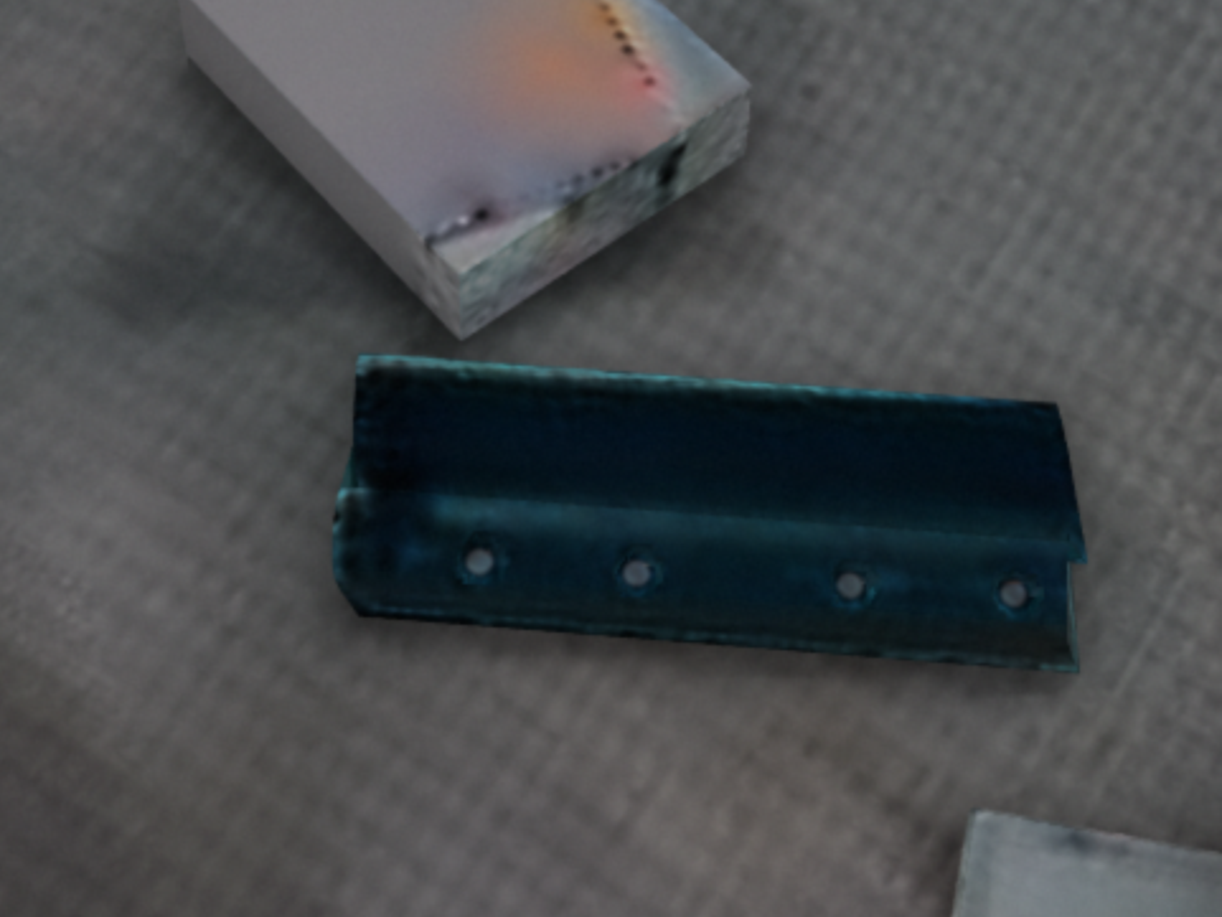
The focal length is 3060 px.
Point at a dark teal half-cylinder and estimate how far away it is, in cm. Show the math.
Position in the image: (872, 504)
Edges: (343, 482), (1084, 539)
Size in pixels = √((1084 − 343)² + (539 − 482)²) = 743 px
Physical size ≈ 17.4 cm
Depth = focal length × physical size / size in pixels = 3060 × 17.4 / 743 = 71.7 cm
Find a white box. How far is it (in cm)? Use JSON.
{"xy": [590, 107], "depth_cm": 77.6}
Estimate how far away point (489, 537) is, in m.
0.717
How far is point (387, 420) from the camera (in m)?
0.733
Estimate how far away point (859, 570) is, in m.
0.711
